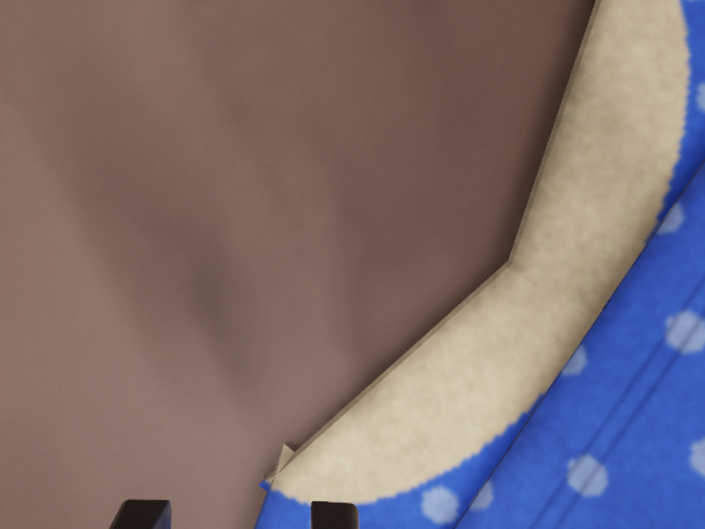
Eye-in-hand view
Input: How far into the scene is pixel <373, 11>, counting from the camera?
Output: 209 mm
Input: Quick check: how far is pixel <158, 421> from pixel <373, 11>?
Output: 109 mm
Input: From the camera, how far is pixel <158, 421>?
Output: 223 mm
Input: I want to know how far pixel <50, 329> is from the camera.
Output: 224 mm
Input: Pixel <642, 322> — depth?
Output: 193 mm
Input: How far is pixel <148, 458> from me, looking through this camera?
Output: 224 mm
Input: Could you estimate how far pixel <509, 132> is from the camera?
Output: 208 mm
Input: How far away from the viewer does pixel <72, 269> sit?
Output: 222 mm
